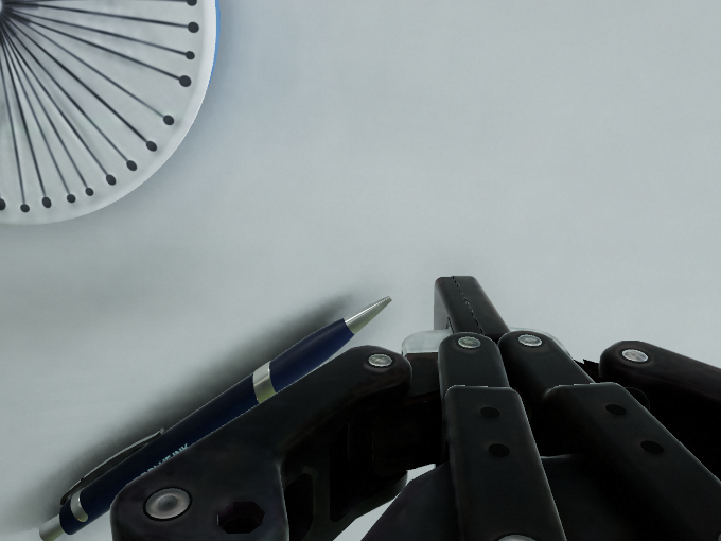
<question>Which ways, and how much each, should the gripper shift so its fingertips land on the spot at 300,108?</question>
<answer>Left by 4.1 cm, up by 4.9 cm, forward by 3.6 cm</answer>
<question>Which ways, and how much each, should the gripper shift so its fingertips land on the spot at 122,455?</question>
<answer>Left by 10.3 cm, down by 6.4 cm, forward by 2.8 cm</answer>
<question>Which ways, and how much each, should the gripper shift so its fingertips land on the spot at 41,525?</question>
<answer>Left by 13.3 cm, down by 9.1 cm, forward by 2.7 cm</answer>
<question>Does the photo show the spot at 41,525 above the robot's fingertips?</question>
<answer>No</answer>
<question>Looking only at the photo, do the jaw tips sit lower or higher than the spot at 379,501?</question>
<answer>Higher</answer>
